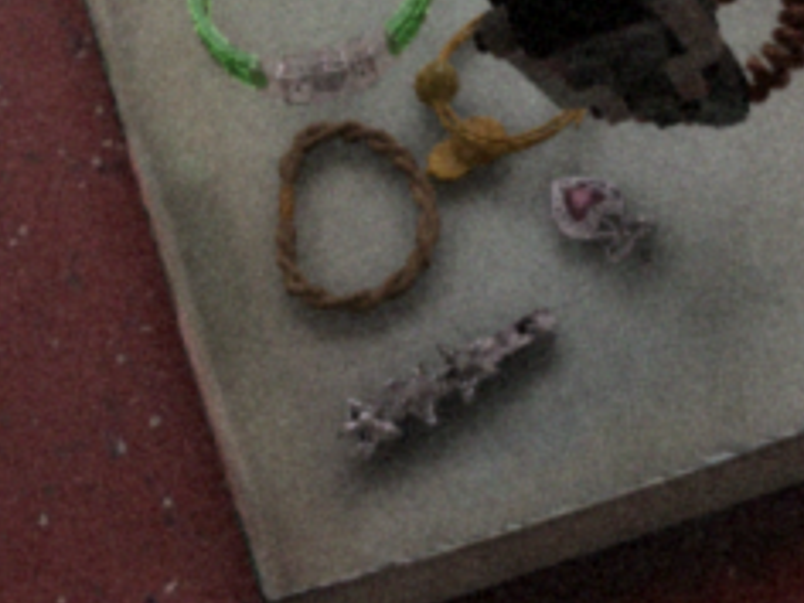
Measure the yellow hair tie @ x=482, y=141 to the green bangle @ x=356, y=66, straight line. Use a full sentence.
From the yellow hair tie @ x=482, y=141 to the green bangle @ x=356, y=66 it is 1.8 in.
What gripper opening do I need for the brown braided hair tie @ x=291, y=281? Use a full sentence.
The span of the brown braided hair tie @ x=291, y=281 from edge to edge is 1.8 in.
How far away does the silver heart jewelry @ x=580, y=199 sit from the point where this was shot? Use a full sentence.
From the viewpoint of this photo, the silver heart jewelry @ x=580, y=199 is 18.6 in away.
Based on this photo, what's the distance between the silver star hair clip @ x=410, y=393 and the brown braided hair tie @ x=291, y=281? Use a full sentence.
The direct distance between the silver star hair clip @ x=410, y=393 and the brown braided hair tie @ x=291, y=281 works out to 2.2 in.
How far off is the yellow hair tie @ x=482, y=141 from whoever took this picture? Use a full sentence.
From the viewpoint of this photo, the yellow hair tie @ x=482, y=141 is 18.9 in away.
